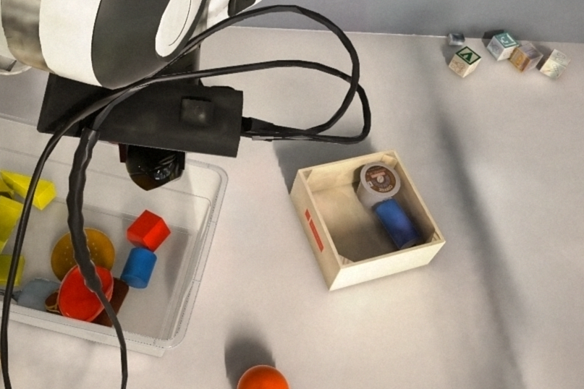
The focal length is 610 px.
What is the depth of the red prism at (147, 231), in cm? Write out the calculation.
Real size ~ 3.9 cm
Endpoints: (135, 220), (161, 243)
Size in the image = sqrt((161 - 135)**2 + (243 - 220)**2) = 35 px
Distance = focal length * real size / size in the image = 610 * 3.9 / 35 = 68.0 cm
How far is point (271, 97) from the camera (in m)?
0.873
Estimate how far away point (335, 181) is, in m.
0.775
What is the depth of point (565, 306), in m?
0.723
